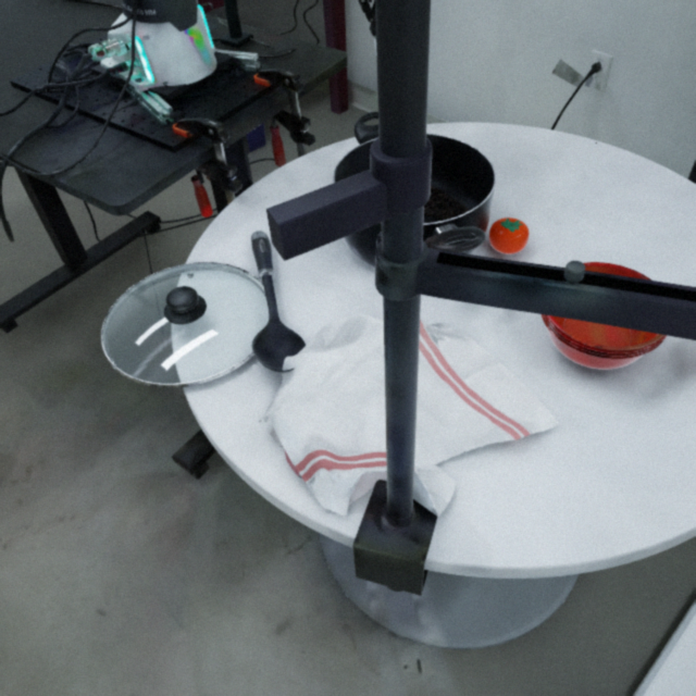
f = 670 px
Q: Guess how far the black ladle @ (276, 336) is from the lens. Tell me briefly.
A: The depth of the black ladle @ (276, 336) is 3.0 feet.
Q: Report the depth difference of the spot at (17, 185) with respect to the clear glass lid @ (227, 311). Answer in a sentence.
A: The offset in depth of the spot at (17, 185) relative to the clear glass lid @ (227, 311) is 5.3 feet.
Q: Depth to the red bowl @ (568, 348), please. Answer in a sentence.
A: The distance between the lens and the red bowl @ (568, 348) is 2.8 feet.
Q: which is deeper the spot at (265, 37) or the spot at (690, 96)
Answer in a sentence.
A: Seen from the camera, of the spot at (265, 37) and the spot at (690, 96) the further one is the spot at (690, 96).
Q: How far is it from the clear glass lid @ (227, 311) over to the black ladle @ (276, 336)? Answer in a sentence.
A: Taking depth into account, the clear glass lid @ (227, 311) and the black ladle @ (276, 336) are 0.3 feet apart.
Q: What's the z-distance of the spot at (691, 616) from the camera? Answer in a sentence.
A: The spot at (691, 616) lies at roughly 4.3 feet from the camera.
